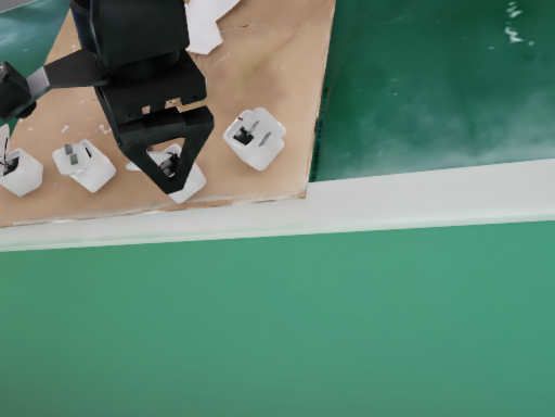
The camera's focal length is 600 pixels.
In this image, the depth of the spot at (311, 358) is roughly 16 in.
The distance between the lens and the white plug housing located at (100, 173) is 22 in.
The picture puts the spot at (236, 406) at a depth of 16 in.
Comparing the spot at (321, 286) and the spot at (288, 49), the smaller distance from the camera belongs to the spot at (321, 286).
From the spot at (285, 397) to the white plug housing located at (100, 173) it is 11 in.
